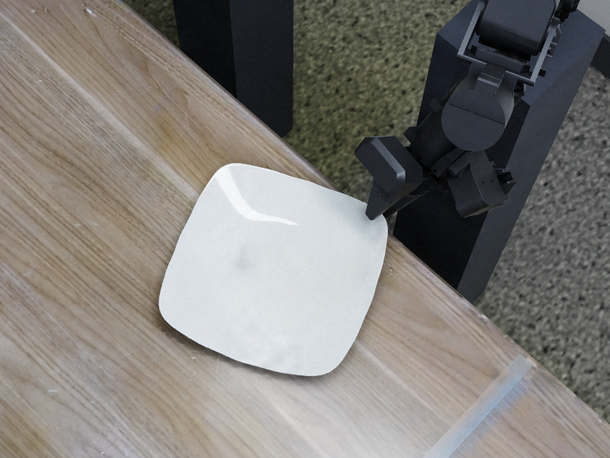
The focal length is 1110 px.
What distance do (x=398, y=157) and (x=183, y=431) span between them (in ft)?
1.130

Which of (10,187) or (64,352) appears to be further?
(10,187)

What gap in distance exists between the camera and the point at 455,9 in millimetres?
2345

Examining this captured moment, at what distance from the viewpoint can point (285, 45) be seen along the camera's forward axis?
6.309 feet

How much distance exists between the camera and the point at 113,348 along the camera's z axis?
3.713 ft

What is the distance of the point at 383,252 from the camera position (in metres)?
1.153

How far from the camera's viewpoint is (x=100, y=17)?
4.239ft

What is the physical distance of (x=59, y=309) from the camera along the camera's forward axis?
1148mm

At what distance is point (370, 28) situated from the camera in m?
2.323

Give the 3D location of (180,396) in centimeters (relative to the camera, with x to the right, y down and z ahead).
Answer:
(-12.5, 16.8, 111.3)

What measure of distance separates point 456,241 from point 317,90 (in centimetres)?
69.8

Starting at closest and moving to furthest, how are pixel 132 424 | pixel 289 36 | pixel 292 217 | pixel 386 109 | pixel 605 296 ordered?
pixel 132 424
pixel 292 217
pixel 289 36
pixel 605 296
pixel 386 109

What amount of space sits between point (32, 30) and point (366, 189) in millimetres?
1003

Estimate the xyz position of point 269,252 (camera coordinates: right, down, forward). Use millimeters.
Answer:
(-38, 25, 1171)

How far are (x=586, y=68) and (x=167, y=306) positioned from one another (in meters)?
0.608

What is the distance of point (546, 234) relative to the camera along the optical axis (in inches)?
84.27

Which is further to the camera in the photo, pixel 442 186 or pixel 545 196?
pixel 545 196
